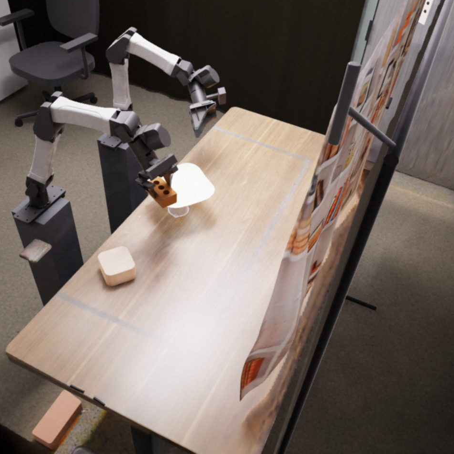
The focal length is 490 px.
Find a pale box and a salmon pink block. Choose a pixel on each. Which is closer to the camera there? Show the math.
Pale box: pixel (116, 267), depth ~ 149.0 cm
Salmon pink block: pixel (48, 432), depth ~ 196.0 cm
Comparison: 149.0 < 196.0
Closer to the camera: pale box
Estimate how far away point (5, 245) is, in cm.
271.7
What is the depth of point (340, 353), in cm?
239.3
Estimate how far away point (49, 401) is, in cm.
211.1
